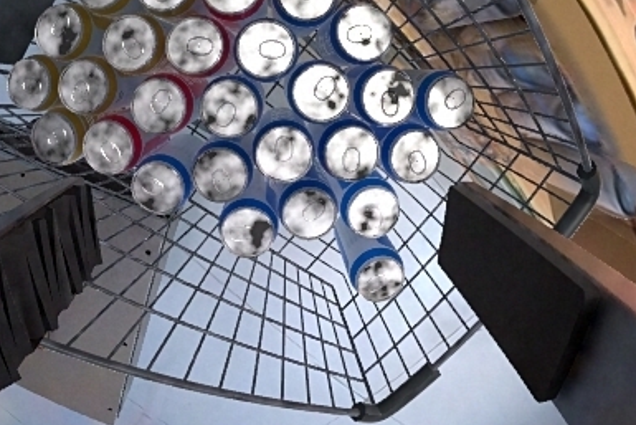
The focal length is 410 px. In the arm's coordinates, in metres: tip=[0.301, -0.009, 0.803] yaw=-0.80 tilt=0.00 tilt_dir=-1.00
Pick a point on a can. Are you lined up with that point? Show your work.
Can: pixel (154, 184)
Going straight down, the gripper lands at: (272, 82)
Error right in the image ≈ -0.118 m
Error up in the image ≈ -0.081 m
Image right, in the arm's axes = (cos(yaw), sin(yaw)) = (cos(-0.80), sin(-0.80)) = (0.697, -0.717)
Image up, in the arm's axes = (-sin(yaw), cos(yaw)) = (0.717, 0.697)
Move = error right × image right + error up × image up = -0.118 × (0.697, -0.717) + (-0.081) × (0.717, 0.697) = (-0.140, 0.028) m
Target = tip + move = (0.301, -0.009) + (-0.140, 0.028) = (0.161, 0.019) m
Distance to move = √((-0.140)² + 0.028²) = 0.143 m
Lined up (within 0.02 m)? 0.143 ≥ 0.02, so no
